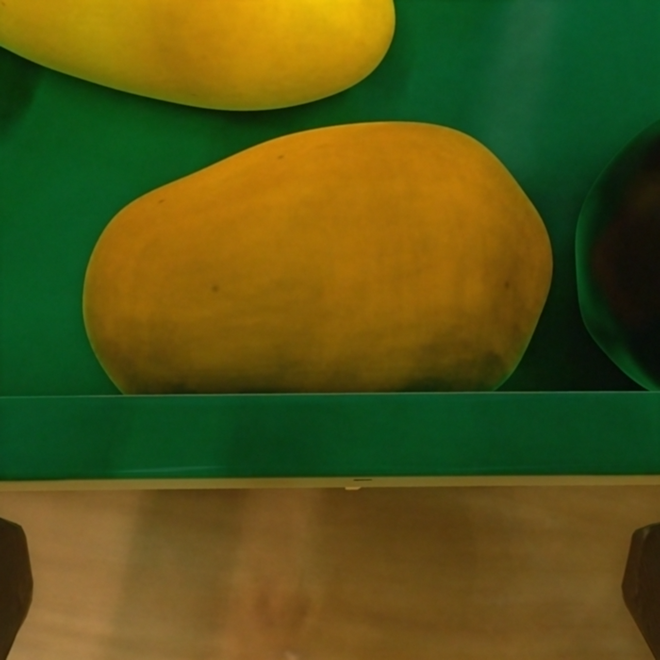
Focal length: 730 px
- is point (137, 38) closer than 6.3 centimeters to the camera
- No
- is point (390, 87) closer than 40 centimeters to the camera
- Yes
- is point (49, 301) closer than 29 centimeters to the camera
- Yes
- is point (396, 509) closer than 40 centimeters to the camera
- Yes
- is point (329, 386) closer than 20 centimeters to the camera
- Yes
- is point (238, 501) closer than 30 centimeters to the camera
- Yes
